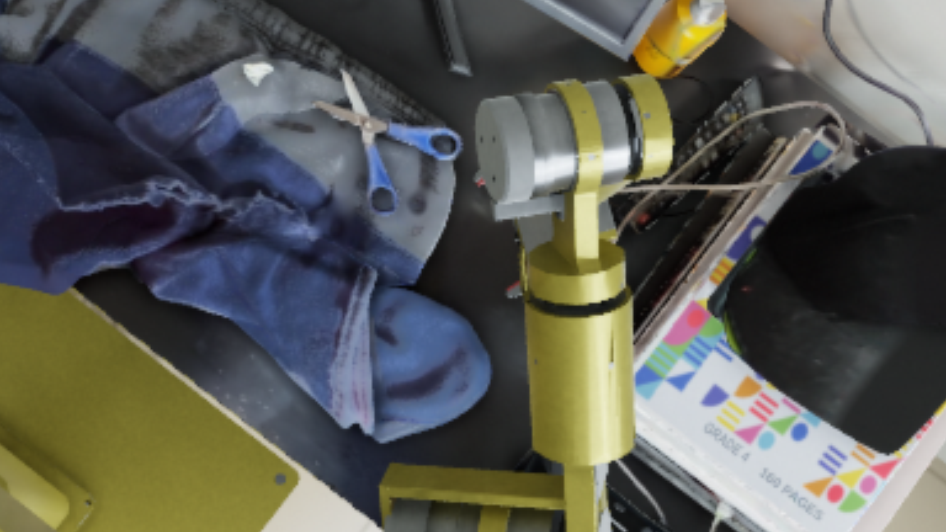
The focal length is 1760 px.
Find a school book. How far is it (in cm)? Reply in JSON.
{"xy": [698, 464], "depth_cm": 141.1}
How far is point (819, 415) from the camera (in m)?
1.389
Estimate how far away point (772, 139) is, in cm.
149.7
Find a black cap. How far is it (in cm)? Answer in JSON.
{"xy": [929, 230], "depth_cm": 138.0}
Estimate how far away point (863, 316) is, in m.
1.394
